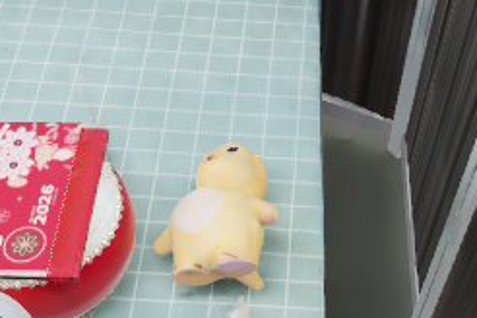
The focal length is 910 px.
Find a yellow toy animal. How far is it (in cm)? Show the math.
Location: (229, 181)
Edges: (204, 284), (232, 143)
Apparent size = sqrt((232 - 204)^2 + (284 - 143)^2) = 144 px
Actual size: about 19.3 cm
Depth = focal length * actual size / apparent size = 910 * 19.3 / 144 = 122.0 cm
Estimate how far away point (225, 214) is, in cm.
111.2
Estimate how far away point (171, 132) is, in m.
1.32
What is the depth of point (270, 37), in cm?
144.8
